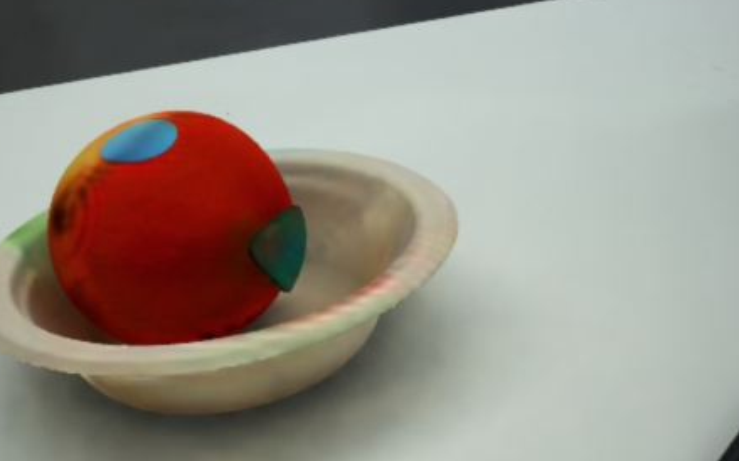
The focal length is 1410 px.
Could you work out the distance between the spot at column 239, row 206 and the red round toy at column 148, row 264 in centimetres? Roughly 3cm in a straight line.
Relative to the camera, is the spot at column 303, row 58 nearer than the spot at column 467, row 244? Answer yes or no. no
The red round toy at column 148, row 264 is how far from the camera in centimetres? Somewhere near 43cm.
The spot at column 633, row 268 — depth in centimetres? About 49cm from the camera.
Which one's nearer, the spot at column 217, row 231 or the spot at column 483, row 214? The spot at column 217, row 231 is closer to the camera.
I'd like the distance from the camera to the spot at column 531, row 372. (in centimetres) It's 43cm away.
Estimate the true distance between the spot at column 483, row 214 and the spot at column 531, row 372. (in centimetres) ~12cm
For this image, determine the depth of the spot at column 239, row 206. (in centimetres) Depth: 43cm.
